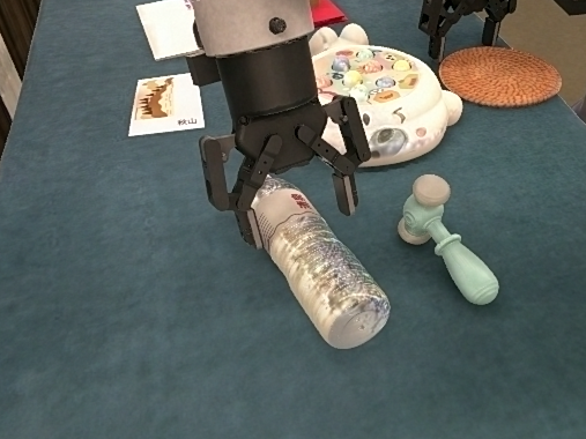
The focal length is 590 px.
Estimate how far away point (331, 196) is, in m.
0.64
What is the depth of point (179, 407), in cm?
46.8
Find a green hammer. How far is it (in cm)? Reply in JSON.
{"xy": [413, 224], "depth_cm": 55.1}
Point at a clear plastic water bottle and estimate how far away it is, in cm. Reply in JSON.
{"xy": [309, 238], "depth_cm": 51.1}
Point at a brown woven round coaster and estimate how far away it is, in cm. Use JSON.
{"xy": [482, 73], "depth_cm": 79.7}
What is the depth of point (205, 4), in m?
0.42
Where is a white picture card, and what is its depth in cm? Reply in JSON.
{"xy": [179, 108], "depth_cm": 77.5}
